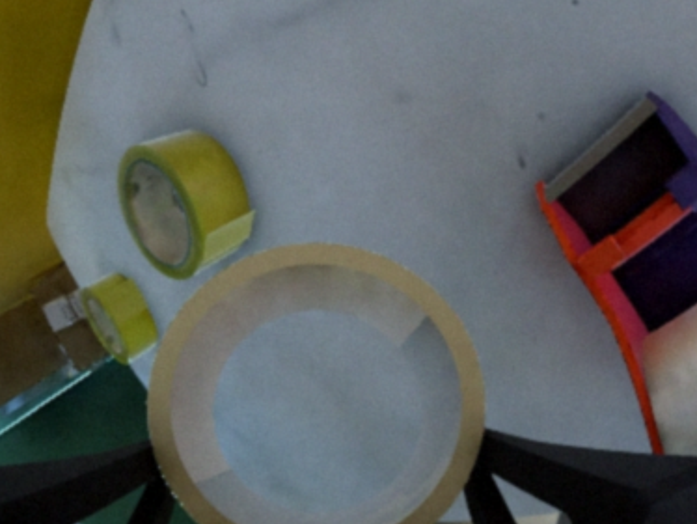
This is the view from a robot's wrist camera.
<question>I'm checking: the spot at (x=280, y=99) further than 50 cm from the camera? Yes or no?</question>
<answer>no</answer>
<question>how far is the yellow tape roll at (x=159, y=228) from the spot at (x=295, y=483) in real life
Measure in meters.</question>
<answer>0.345 m</answer>
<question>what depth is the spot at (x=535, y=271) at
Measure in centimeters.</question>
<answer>19.3 cm</answer>
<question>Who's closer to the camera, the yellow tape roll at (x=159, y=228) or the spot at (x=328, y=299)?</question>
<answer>the spot at (x=328, y=299)</answer>
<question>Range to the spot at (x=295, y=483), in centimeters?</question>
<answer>44.8 cm</answer>
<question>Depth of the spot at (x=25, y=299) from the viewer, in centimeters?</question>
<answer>87.6 cm</answer>
